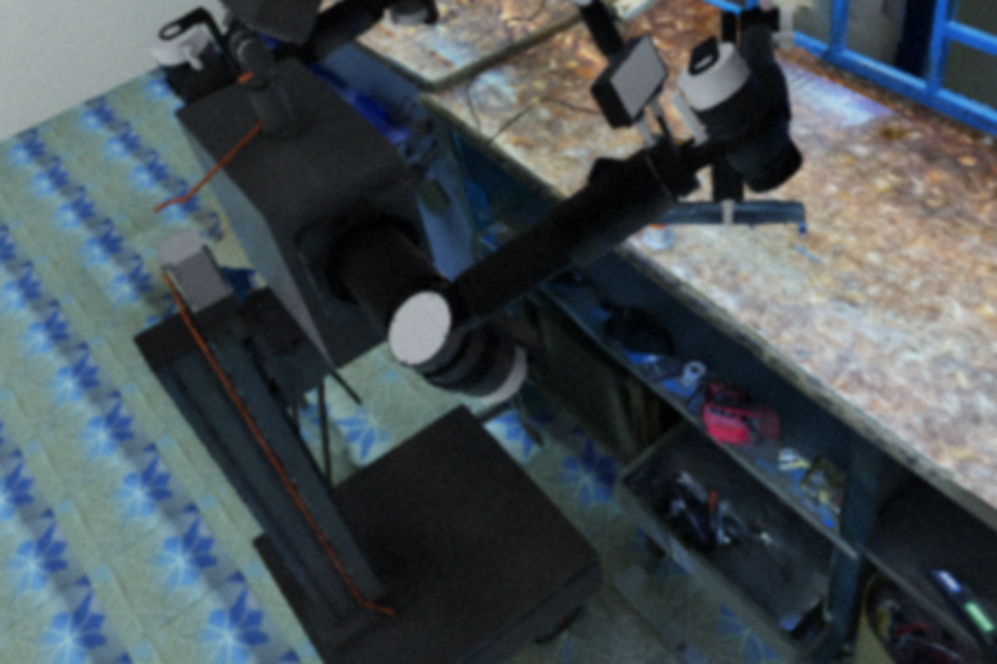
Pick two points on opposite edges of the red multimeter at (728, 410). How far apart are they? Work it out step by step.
True size ≈ 12.6 cm
Edge pixels: (700, 410), (774, 410)
Size in the image = 774 − 700 = 74 px
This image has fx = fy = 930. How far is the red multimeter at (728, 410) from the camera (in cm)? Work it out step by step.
Depth = focal length × true size ÷ size in the image = 930 × 12.6 ÷ 74 = 158.4 cm
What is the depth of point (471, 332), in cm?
97.6
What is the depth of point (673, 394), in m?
1.677
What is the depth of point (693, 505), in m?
1.808
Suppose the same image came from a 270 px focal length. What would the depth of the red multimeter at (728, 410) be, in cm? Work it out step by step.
Depth = focal length × true size ÷ size in the image = 270 × 12.6 ÷ 74 = 46.0 cm
